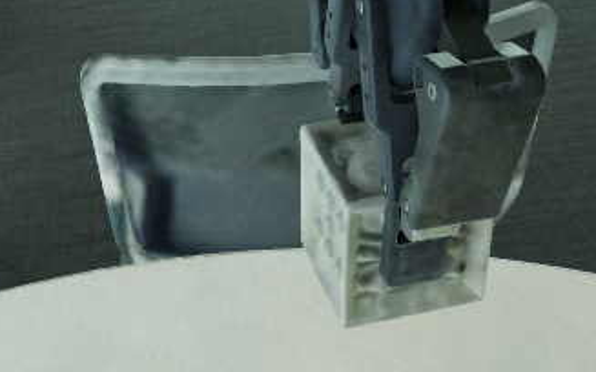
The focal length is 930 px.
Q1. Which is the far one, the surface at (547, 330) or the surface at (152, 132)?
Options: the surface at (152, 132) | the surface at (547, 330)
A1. the surface at (152, 132)

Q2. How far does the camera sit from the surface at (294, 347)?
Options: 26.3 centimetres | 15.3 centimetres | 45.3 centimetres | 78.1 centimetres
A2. 45.3 centimetres

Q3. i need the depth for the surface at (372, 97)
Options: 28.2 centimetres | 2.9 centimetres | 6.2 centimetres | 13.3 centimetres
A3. 28.2 centimetres

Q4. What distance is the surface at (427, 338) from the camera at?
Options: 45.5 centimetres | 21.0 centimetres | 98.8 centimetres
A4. 45.5 centimetres

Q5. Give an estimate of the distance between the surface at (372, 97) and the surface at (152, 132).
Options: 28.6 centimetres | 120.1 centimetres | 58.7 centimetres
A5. 58.7 centimetres

